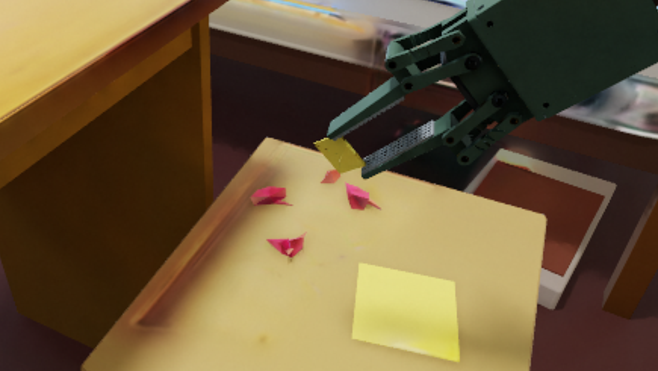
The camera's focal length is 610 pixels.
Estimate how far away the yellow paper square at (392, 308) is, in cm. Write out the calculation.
Physical size ≈ 9.9 cm
Endpoints: (355, 301), (456, 321)
Size in the image = √((456 − 355)² + (321 − 301)²) = 103 px
Distance = focal length × physical size ÷ size in the image = 610 × 9.9 ÷ 103 = 58.6 cm
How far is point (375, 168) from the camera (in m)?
0.488
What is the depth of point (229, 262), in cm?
65.1
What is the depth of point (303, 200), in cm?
73.7
